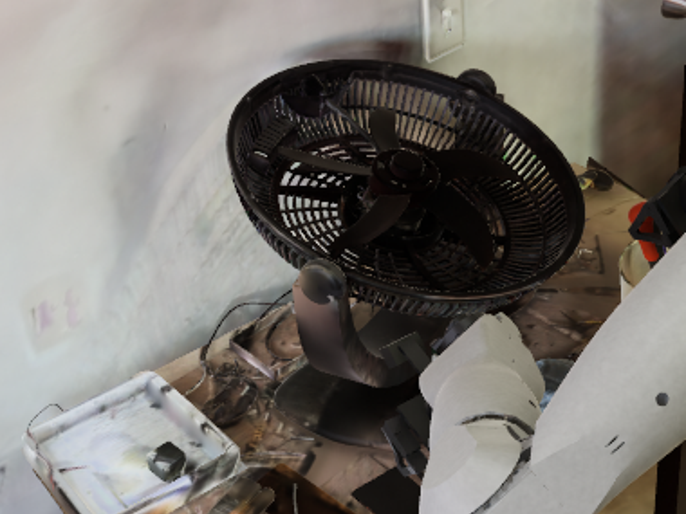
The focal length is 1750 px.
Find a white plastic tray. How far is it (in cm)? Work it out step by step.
Pixel: (111, 464)
Opposite edges: (52, 493), (198, 410)
Size in the image = sqrt((198 - 52)^2 + (493 - 410)^2) = 168 px
Actual size ≈ 21.8 cm
Distance from the camera = focal length * actual size / size in the image = 1750 * 21.8 / 168 = 227.1 cm
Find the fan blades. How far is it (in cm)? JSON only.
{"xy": [390, 215], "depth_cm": 214.2}
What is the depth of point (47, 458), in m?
2.208
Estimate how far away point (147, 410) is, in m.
2.304
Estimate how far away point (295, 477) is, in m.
2.177
